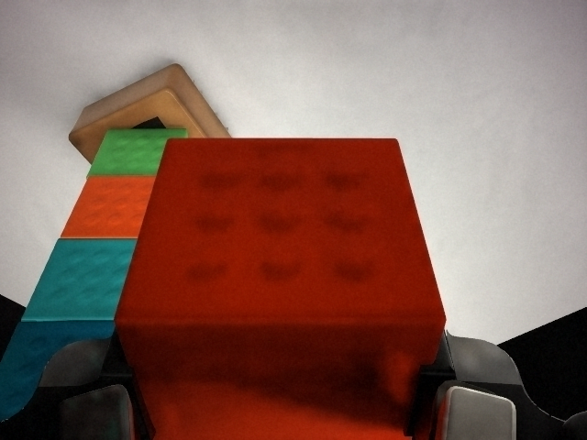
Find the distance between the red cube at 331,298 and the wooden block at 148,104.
about 303 millimetres
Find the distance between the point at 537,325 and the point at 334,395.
about 549 millimetres
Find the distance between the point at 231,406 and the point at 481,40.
about 338 millimetres
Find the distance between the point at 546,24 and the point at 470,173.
about 126 millimetres
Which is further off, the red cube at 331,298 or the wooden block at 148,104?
the wooden block
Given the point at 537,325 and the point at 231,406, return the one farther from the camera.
the point at 537,325
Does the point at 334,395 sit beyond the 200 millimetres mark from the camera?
nope
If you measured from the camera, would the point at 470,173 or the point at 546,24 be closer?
the point at 546,24
